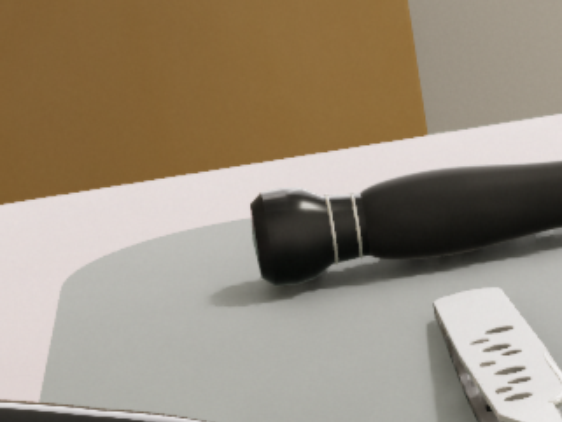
Prompt: Can you tell me which is farther away, the surface at (365, 366) or the curved metal tweezers at (512, 417)? Reply in plain English.
Response: Between the surface at (365, 366) and the curved metal tweezers at (512, 417), the more distant from the lens is the surface at (365, 366).

Prompt: Which is the more faraway one, the surface at (328, 232) or the surface at (522, 414)? Reply in plain English.
Response: In terms of distance to the camera, between the surface at (328, 232) and the surface at (522, 414) the larger belongs to the surface at (328, 232).

Prompt: depth from camera for the surface at (182, 258)
I need it in centimetres. Reply in plain English.
Response: The surface at (182, 258) lies at roughly 46.3 cm from the camera.

Prompt: Which one's further back, the surface at (400, 189) or the surface at (499, 393)? Reply in plain English.
Response: Measured from the camera, the farther of the surface at (400, 189) and the surface at (499, 393) is the surface at (400, 189).

Prompt: How far away from the viewer does the surface at (415, 368) sit in centimetres? Reply in plain English.
Response: The photo places the surface at (415, 368) at a depth of 37.6 cm.

Prompt: Straight-line distance, the surface at (499, 393) to the surface at (328, 232) in centimetres? Reply in plain English.
Response: Straight-line distance, the surface at (499, 393) to the surface at (328, 232): 10.0 cm.

